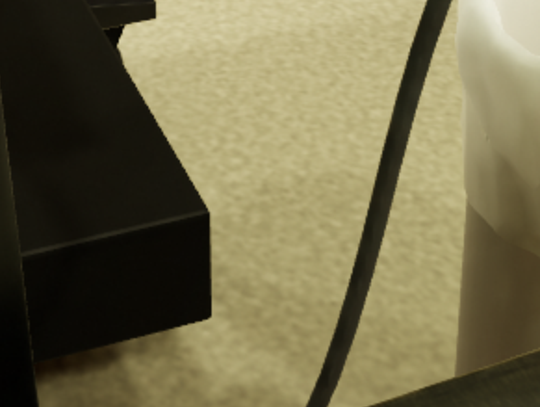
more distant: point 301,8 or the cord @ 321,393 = point 301,8
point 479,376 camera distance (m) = 0.36
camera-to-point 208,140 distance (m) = 1.16
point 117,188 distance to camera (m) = 0.82
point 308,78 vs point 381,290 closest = point 381,290
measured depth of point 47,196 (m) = 0.81
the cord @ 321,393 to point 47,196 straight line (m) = 0.41
